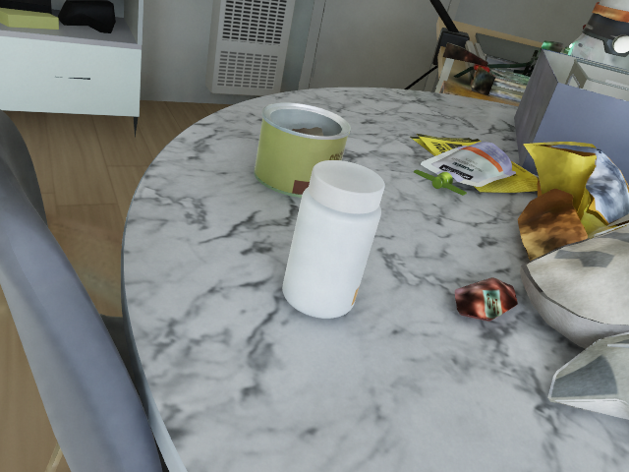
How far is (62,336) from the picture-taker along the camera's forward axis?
0.873 ft

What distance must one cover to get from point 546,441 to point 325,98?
59.7cm

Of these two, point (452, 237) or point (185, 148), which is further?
point (185, 148)

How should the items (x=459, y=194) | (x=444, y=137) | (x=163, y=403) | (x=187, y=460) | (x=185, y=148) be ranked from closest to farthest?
(x=187, y=460) < (x=163, y=403) < (x=185, y=148) < (x=459, y=194) < (x=444, y=137)

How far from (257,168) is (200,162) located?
57mm

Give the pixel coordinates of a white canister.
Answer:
(332,240)

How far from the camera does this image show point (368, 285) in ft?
1.33

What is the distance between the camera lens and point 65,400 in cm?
30.3

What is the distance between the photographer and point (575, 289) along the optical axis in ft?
1.28

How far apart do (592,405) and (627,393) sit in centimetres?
2.1

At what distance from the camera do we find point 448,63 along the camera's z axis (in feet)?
3.79

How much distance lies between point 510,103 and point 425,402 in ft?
3.12

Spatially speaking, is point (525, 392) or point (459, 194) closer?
point (525, 392)

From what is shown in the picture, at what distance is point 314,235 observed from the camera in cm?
33.2

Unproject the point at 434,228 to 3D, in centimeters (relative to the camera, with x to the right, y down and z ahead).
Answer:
(11.3, -0.7, 50.9)

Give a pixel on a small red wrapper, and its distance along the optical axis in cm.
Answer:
(495, 301), 40.3 cm

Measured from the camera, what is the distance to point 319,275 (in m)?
0.34

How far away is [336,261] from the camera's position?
33.6 centimetres

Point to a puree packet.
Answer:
(474, 162)

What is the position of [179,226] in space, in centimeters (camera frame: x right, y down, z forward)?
(-10.6, -0.7, 42.4)
